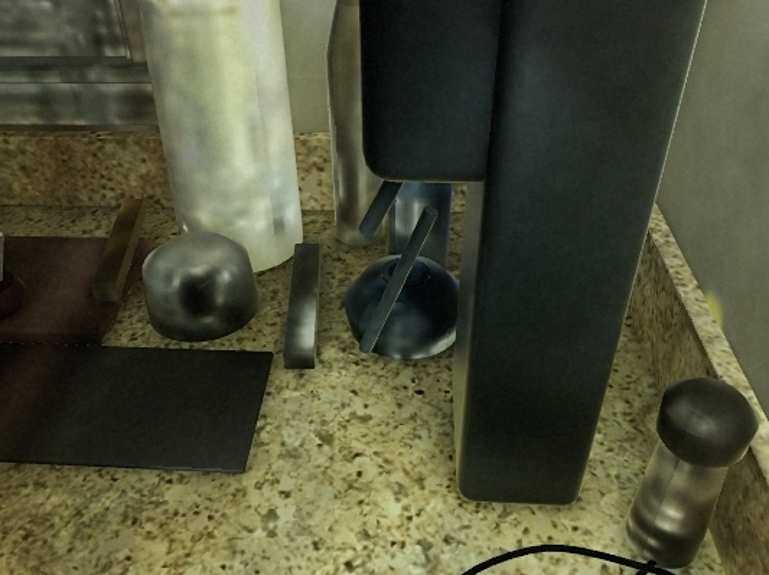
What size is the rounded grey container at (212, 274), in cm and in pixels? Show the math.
Real span ≈ 11.2 cm
Opposite edges: (144, 295), (253, 277)
Span in the image = √((253 - 144)² + (295 - 277)²) = 110 px
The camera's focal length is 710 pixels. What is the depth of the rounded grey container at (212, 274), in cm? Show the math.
Depth = focal length · real span / span in the image = 710 · 11.2 / 110 = 72.3 cm
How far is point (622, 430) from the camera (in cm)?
61.7
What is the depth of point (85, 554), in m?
0.537
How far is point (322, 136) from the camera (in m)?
0.880
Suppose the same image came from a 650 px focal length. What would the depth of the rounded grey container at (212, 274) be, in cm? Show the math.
Depth = focal length · real span / span in the image = 650 · 11.2 / 110 = 66.2 cm
